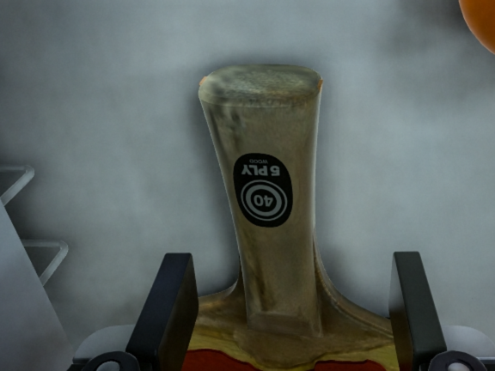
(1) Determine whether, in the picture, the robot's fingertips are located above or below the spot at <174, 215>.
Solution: below
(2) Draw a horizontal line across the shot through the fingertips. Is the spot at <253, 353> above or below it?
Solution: below
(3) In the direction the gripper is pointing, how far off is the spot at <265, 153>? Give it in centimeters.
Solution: 0.6 cm
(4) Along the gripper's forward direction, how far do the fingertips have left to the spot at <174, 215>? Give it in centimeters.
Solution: 4.0 cm
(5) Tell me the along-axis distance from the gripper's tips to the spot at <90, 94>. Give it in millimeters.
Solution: 39 mm
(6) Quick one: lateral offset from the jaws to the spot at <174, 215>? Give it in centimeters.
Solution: 4.5 cm to the left
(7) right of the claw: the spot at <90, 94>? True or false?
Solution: false
